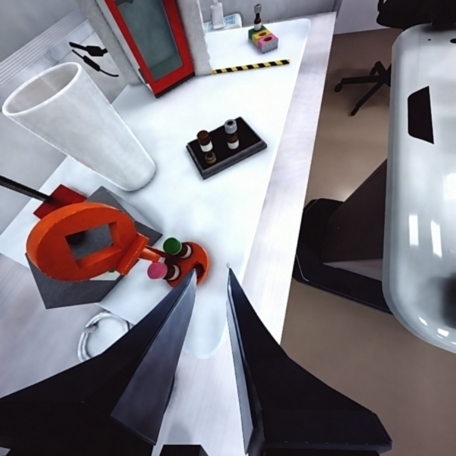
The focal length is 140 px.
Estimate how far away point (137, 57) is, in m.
0.267
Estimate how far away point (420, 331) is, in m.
0.154
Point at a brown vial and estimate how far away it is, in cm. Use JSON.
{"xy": [206, 146], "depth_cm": 19.2}
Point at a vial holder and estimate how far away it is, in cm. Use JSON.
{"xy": [261, 41], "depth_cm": 31.5}
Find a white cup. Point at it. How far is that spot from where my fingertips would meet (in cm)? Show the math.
Where the fingertips would meet: at (212, 275), depth ≈ 10.9 cm
White cup: at (80, 129), depth ≈ 14.4 cm
Ahead = object depth - fingertip depth = 14.4 - 10.9 = 3.5 cm
Right of the fingertips ≈ -14.0 cm
Down from the fingertips ≈ -13.7 cm
Total distance = sqrt(ahead^2 + right^2 + down^2) = sqrt(3.5^2 + (-14.0)^2 + (-13.7)^2) = 19.9 cm
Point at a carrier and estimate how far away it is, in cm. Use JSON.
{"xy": [50, 251], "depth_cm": 5.4}
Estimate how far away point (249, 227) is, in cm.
17.9
